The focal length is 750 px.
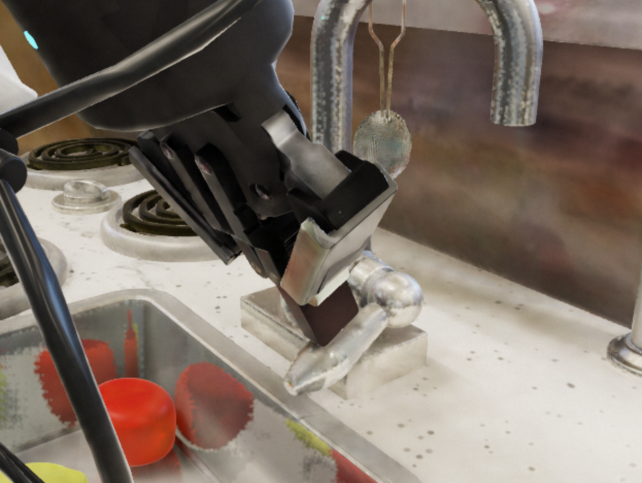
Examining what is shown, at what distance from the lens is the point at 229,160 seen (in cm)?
23.2

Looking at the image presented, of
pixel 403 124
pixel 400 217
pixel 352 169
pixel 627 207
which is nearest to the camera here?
pixel 352 169

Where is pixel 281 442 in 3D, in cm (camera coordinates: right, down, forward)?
(-1.7, 8.8, 33.0)

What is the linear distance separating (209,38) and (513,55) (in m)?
0.198

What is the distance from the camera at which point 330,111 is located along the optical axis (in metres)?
0.330

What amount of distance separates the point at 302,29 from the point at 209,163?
1.190 ft

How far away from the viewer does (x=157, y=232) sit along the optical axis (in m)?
0.498

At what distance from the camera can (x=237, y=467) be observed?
36.4 cm

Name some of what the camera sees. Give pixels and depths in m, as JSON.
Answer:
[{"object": "stove knob", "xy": [97, 192], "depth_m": 0.584}, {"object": "round grey utensil", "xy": [381, 142], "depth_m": 0.430}]

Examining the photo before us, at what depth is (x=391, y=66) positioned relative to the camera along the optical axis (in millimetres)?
413

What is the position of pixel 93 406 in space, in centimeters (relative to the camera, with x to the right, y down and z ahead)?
(-3.1, 2.2, 10.2)

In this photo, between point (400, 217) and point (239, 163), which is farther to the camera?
point (400, 217)

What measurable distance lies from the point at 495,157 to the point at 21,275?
1.228 feet

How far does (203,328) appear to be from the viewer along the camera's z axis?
0.395 m

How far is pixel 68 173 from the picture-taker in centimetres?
63.5

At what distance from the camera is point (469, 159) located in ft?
1.511

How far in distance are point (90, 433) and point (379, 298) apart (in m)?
0.228

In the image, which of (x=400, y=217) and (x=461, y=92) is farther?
(x=400, y=217)
